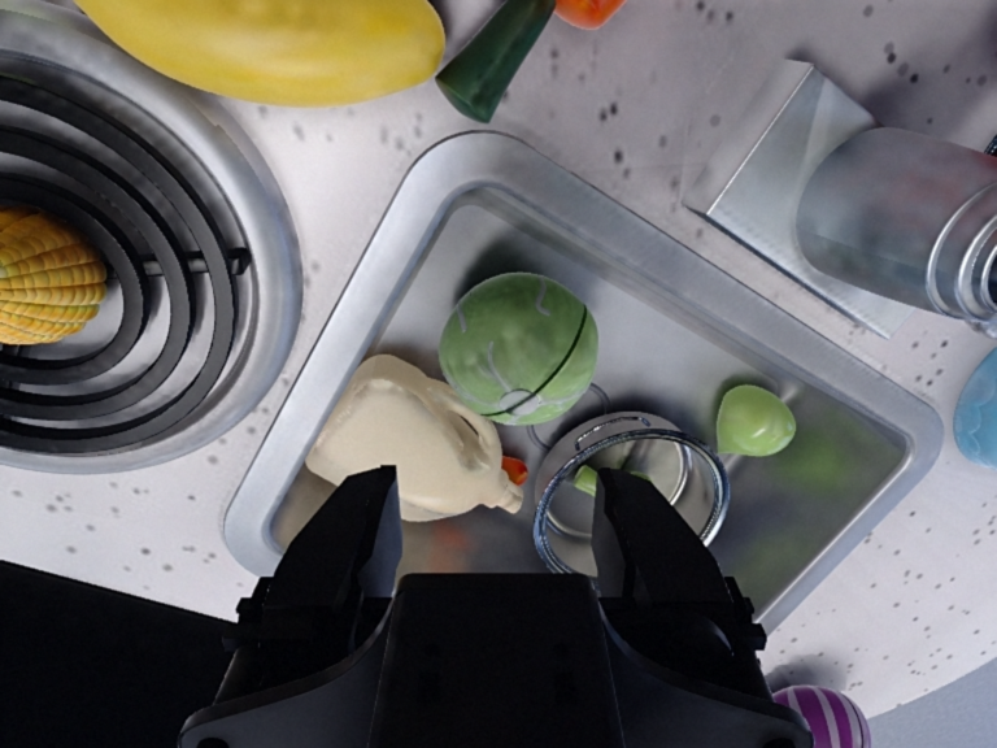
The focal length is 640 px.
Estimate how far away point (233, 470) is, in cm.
22.9
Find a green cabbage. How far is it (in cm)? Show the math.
Location: (521, 322)
Edge pixels: (466, 294), (575, 403)
Apparent size = sqrt((575 - 466)^2 + (403 - 294)^2) = 154 px
Real size: about 6.1 cm
Depth = focal length * real size / apparent size = 640 * 6.1 / 154 = 25.4 cm
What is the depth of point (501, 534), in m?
0.331
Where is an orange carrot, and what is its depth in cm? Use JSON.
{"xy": [486, 81], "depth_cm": 15.9}
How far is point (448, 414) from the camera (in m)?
0.284
